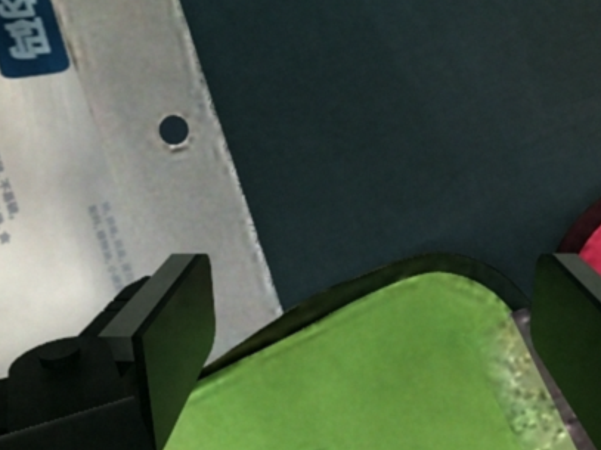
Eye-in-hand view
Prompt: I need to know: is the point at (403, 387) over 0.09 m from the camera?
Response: Yes

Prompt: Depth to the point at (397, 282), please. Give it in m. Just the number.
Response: 0.188

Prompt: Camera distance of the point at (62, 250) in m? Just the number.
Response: 0.188

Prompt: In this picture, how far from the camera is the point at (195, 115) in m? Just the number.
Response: 0.191

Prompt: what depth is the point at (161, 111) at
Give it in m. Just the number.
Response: 0.192

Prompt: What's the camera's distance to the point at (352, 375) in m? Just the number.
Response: 0.193

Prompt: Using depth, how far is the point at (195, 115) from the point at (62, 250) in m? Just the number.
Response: 0.063

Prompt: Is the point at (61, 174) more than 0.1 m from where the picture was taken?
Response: Yes

